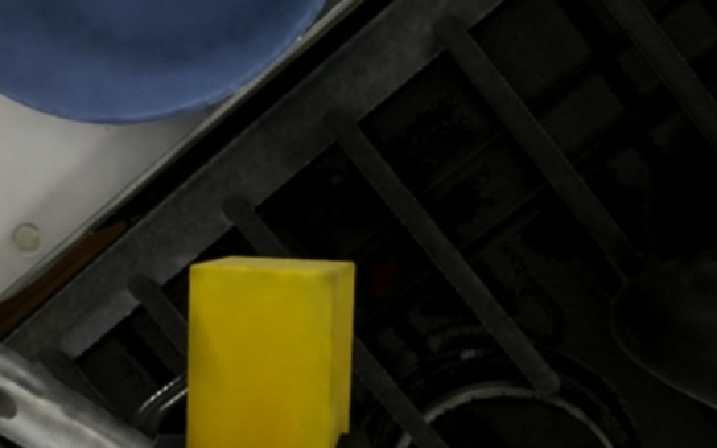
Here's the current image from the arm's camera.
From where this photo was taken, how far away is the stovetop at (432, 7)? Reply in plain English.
Roughly 31 centimeters.

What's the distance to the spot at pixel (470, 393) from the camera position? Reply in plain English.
It's roughly 37 centimeters from the lens.

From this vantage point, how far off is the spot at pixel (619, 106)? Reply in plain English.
Estimated at 36 centimeters.

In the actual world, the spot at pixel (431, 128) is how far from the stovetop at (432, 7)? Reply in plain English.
Looks like 6 centimeters.

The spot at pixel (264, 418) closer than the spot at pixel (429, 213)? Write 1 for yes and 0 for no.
1

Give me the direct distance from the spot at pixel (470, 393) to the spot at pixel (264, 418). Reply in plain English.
Close to 24 centimeters.

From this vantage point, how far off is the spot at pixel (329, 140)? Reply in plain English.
32 centimeters or so.

